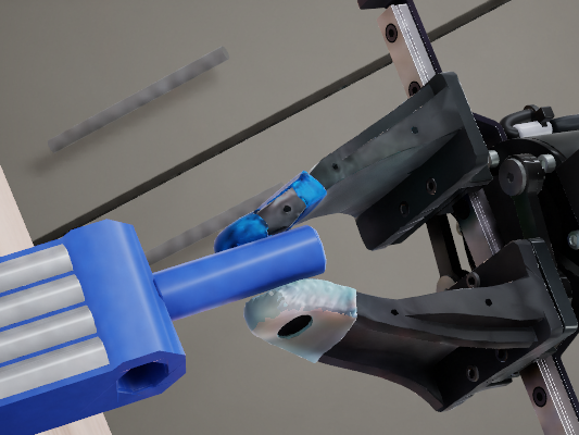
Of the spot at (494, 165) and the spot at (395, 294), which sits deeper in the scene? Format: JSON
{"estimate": "spot at (395, 294)"}

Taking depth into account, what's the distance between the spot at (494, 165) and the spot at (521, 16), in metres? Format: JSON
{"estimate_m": 0.78}

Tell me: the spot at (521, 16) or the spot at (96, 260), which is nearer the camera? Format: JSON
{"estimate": "spot at (96, 260)"}

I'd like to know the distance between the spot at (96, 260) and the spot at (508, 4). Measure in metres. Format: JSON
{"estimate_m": 0.89}

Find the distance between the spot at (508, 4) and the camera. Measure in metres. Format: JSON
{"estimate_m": 1.46}

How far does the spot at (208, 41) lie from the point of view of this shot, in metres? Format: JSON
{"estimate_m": 1.54}

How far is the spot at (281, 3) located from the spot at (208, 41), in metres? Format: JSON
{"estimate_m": 0.06}

